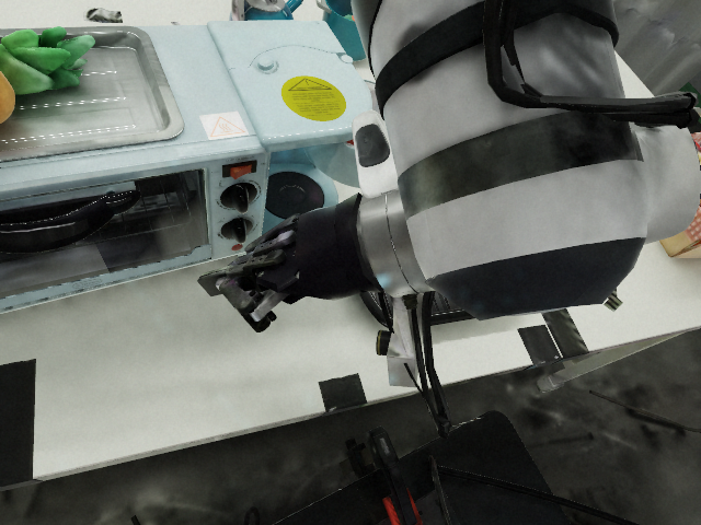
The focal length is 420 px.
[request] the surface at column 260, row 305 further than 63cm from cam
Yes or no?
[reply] no
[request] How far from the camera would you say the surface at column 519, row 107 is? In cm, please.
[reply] 14cm
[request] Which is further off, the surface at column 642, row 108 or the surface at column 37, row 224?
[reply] the surface at column 37, row 224
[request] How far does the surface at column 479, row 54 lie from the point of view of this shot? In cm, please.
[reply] 14cm
